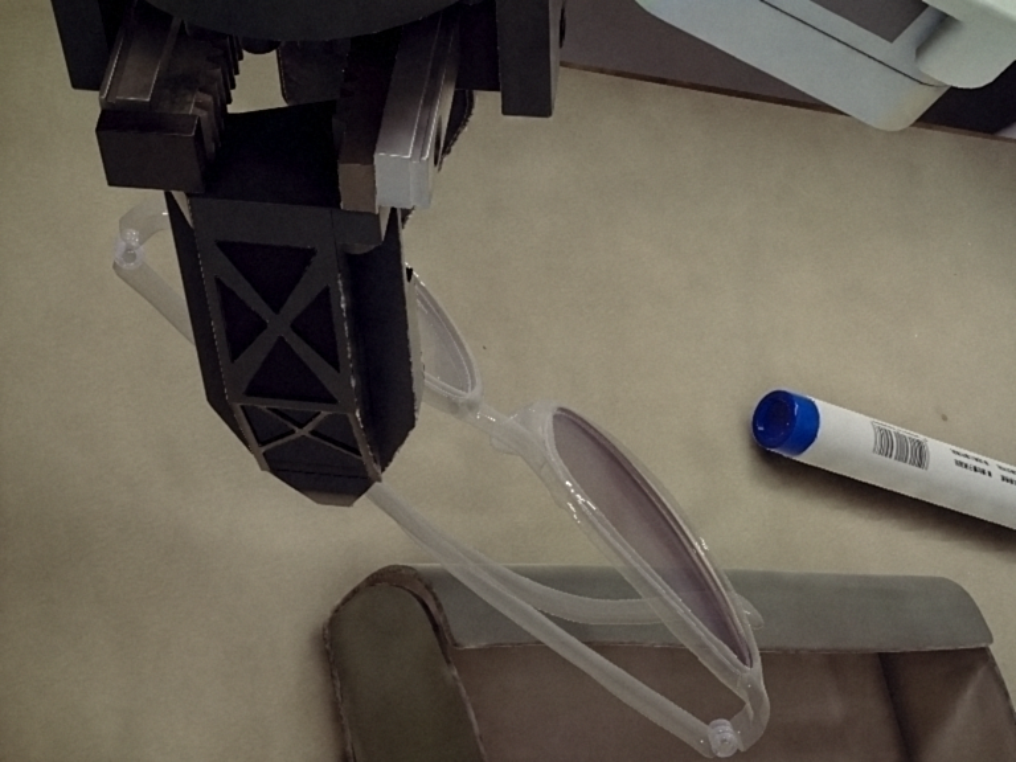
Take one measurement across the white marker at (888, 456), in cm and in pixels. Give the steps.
True span: about 1.3 cm
Edges: (879, 485), (899, 427)
Span in pixels = sqrt((899 - 879)^2 + (485 - 427)^2) = 61 px
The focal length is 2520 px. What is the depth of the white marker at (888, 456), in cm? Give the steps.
Distance = focal length * true span / span in pixels = 2520 * 1.3 / 61 = 53.7 cm
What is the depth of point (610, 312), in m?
0.516
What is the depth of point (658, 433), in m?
0.511
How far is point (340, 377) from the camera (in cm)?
31.8
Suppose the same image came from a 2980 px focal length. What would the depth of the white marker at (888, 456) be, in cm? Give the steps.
Distance = focal length * true span / span in pixels = 2980 * 1.3 / 61 = 63.5 cm
